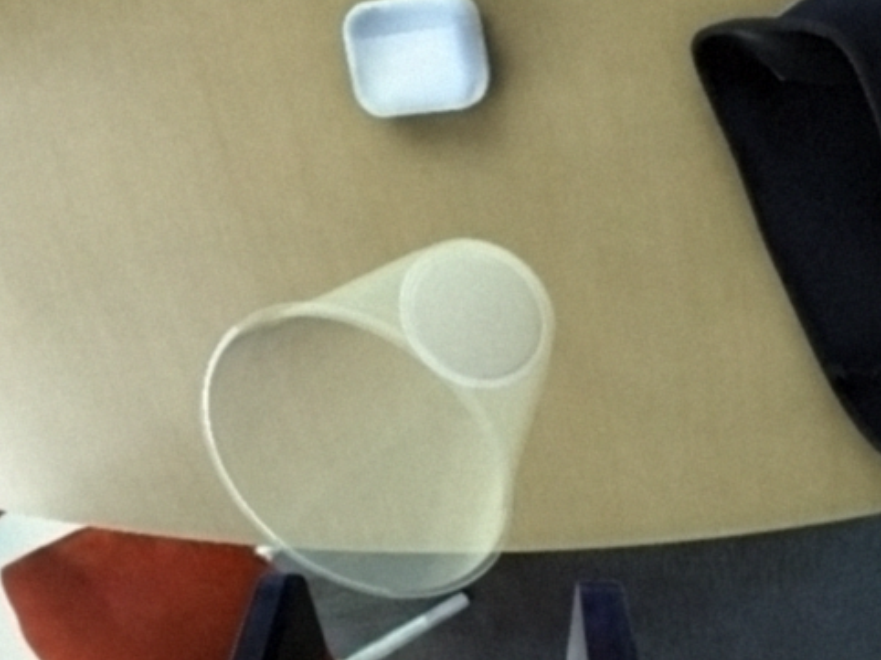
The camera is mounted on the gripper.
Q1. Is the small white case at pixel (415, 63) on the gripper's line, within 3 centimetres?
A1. No.

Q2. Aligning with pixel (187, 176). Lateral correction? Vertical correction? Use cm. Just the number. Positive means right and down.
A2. [-13.1, -2.2]

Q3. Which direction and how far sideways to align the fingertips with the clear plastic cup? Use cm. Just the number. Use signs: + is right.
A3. -3.3

